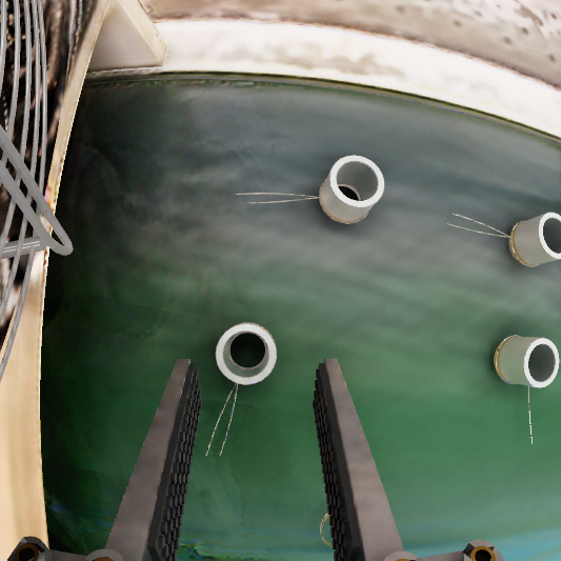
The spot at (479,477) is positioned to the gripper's right.
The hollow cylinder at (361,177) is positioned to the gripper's right.
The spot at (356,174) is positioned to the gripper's right.
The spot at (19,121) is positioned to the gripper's left.
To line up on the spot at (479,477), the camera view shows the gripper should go down.
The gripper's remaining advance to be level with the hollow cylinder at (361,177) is 7.3 cm.
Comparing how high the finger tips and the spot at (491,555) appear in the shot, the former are higher.
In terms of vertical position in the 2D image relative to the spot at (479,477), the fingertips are further up.
